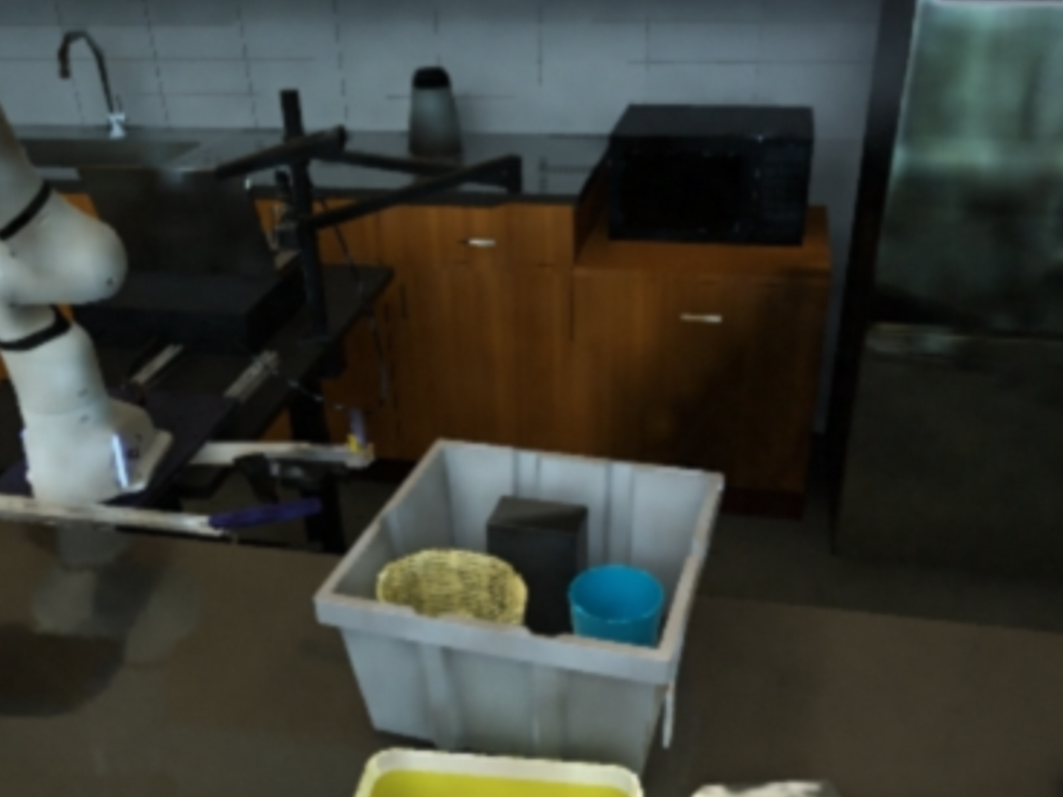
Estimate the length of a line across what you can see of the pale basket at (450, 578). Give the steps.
Physical size: about 14.0 cm
Opposite edges: (379, 576), (527, 591)
Size in the image = sqrt((527 - 379)^2 + (591 - 576)^2) = 149 px
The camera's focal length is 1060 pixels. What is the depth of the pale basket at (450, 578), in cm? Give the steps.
Distance = focal length * physical size / size in the image = 1060 * 14.0 / 149 = 99.6 cm
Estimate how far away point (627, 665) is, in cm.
81.2
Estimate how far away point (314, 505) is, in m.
1.412
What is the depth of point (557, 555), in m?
1.003
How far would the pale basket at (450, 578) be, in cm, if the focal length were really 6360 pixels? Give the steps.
Distance = focal length * physical size / size in the image = 6360 * 14.0 / 149 = 597.6 cm
